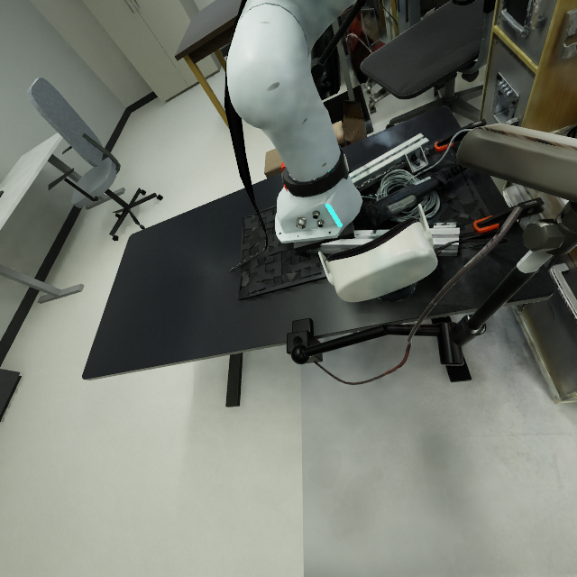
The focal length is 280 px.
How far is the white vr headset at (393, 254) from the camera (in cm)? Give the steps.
True size ≈ 18.0 cm
Opposite edges: (331, 284), (431, 236)
Size in the image = √((431 − 331)² + (284 − 236)²) = 111 px
Distance = focal length × true size ÷ size in the image = 280 × 18.0 ÷ 111 = 45.4 cm
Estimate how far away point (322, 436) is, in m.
1.160
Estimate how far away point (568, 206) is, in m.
0.177
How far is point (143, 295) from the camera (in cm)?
93.8
